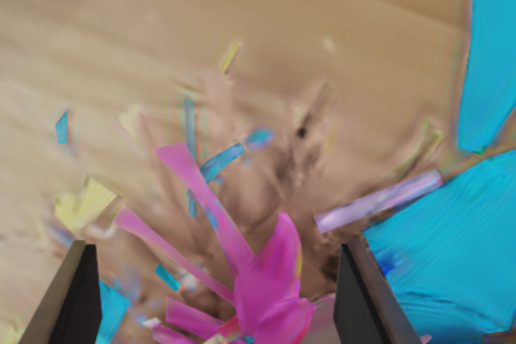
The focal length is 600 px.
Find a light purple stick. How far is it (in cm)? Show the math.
Pixel: (324, 223)
Endpoints: (317, 225), (440, 177)
Apparent span = sqrt((440 - 317)^2 + (225 - 177)^2) = 132 px
Real span: about 4.0 cm
Depth = focal length * real span / apparent span = 600 * 4.0 / 132 = 18.2 cm
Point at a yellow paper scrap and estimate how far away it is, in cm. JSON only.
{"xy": [77, 214], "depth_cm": 19.5}
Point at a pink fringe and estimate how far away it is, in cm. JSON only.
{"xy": [273, 274], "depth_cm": 19.0}
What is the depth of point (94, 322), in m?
0.186
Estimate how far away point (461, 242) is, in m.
0.194
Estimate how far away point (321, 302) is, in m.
0.205
